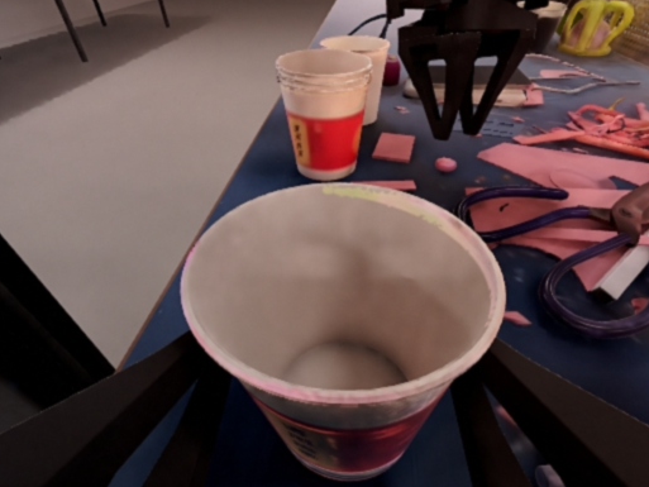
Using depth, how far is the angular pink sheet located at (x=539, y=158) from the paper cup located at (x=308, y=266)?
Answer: 11.6 inches
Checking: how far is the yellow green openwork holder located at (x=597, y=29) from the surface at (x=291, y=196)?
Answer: 31.0 inches
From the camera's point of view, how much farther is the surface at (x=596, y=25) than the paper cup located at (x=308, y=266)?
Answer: 17.6 inches
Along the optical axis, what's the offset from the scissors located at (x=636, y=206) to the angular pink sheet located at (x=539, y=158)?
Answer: 3.2 inches
